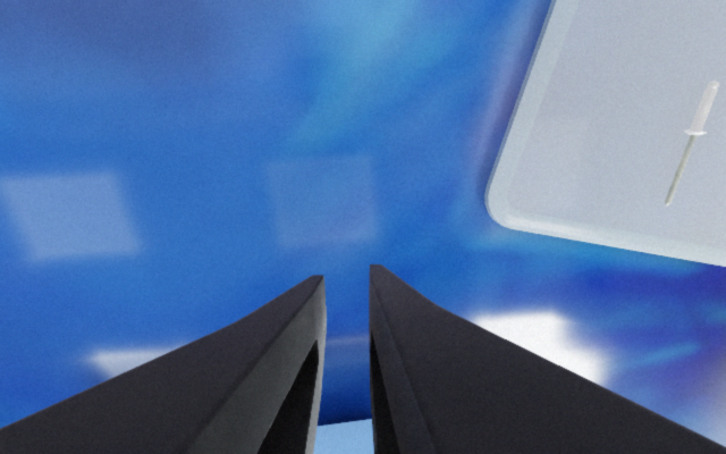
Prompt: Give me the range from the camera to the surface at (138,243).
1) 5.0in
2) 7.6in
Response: 1

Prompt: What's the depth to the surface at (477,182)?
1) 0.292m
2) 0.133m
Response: 2

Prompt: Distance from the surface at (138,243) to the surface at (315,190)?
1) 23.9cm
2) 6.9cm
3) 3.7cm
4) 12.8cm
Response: 2

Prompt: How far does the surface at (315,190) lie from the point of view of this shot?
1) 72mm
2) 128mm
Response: 2

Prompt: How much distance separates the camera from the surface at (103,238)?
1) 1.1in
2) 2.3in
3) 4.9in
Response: 3

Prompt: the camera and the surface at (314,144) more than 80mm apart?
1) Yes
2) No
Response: 1

